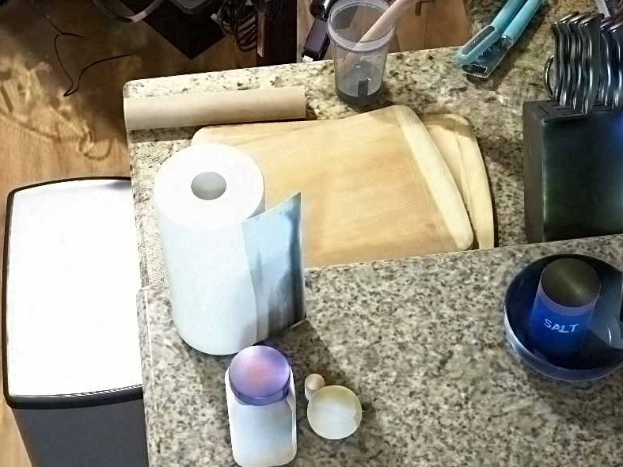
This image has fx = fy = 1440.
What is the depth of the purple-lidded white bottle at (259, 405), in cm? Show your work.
Physical size ≈ 8.0 cm
Edges: (228, 409), (296, 402)
Apparent size = sqrt((296 - 228)^2 + (409 - 402)^2) = 68 px
Distance = focal length * physical size / apparent size = 1440 * 8.0 / 68 = 169.4 cm
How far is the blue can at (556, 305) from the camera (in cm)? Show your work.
Physical size ≈ 7.2 cm
Edges: (534, 300), (592, 315)
Apparent size = sqrt((592 - 534)^2 + (315 - 300)^2) = 60 px
Distance = focal length * physical size / apparent size = 1440 * 7.2 / 60 = 172.8 cm
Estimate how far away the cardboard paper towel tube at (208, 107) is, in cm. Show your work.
Physical size ≈ 27.7 cm
Edges: (124, 114), (305, 101)
Apparent size = sqrt((305 - 124)^2 + (114 - 101)^2) = 181 px
Distance = focal length * physical size / apparent size = 1440 * 27.7 / 181 = 220.4 cm
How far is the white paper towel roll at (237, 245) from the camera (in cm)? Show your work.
Physical size ≈ 16.8 cm
Edges: (164, 256), (301, 236)
Apparent size = sqrt((301 - 164)^2 + (256 - 236)^2) = 138 px
Distance = focal length * physical size / apparent size = 1440 * 16.8 / 138 = 175.3 cm
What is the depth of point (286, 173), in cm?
213.2
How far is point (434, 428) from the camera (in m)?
1.805
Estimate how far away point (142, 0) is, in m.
3.332
